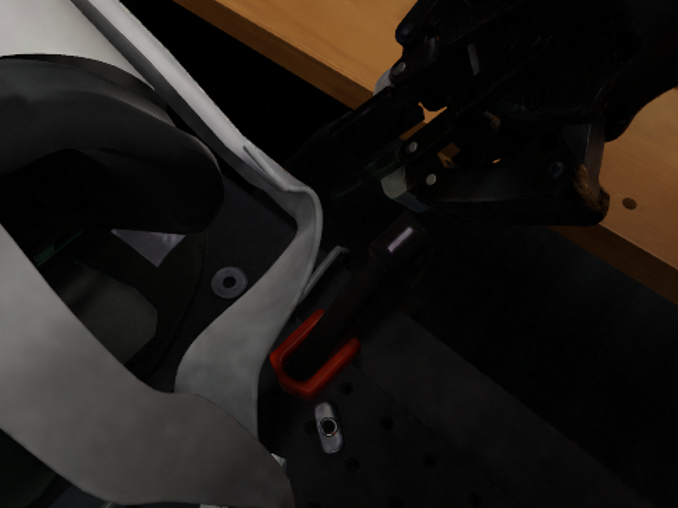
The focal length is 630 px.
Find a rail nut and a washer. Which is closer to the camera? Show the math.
Rail nut: at (336, 437), depth ≈ 29.5 cm
Washer: at (219, 292), depth ≈ 35.0 cm
Compare the depths: 29.5 < 35.0
Closer to the camera: rail nut
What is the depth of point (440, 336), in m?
1.249
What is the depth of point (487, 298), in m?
1.297
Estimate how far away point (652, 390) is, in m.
1.191
